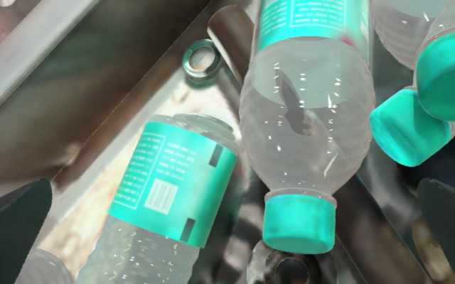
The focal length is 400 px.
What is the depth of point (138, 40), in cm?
26.7
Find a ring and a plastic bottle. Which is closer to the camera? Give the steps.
Ring: pixel (186, 63), depth ≈ 28.6 cm
Plastic bottle: pixel (192, 167), depth ≈ 21.5 cm
Comparison: 21.5 < 28.6
Closer to the camera: plastic bottle
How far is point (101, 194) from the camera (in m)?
0.28
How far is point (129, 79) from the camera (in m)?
0.28
